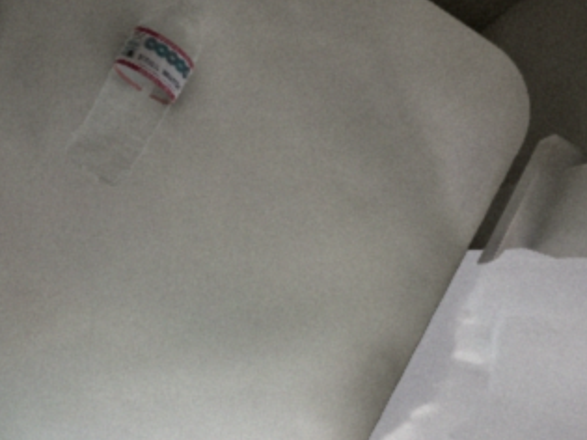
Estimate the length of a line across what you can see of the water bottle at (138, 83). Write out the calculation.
Real size ≈ 6.0 cm
Endpoints: (113, 68), (172, 104)
Apparent size = sqrt((172 - 113)^2 + (104 - 68)^2) = 69 px
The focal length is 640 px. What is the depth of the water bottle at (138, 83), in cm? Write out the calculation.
Distance from the camera = focal length * real size / apparent size = 640 * 6.0 / 69 = 55.7 cm
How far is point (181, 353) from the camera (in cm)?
62.8
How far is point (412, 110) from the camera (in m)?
0.68
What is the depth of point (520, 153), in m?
0.91
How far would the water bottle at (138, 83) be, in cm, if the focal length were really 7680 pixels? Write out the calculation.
Distance from the camera = focal length * real size / apparent size = 7680 * 6.0 / 69 = 667.8 cm
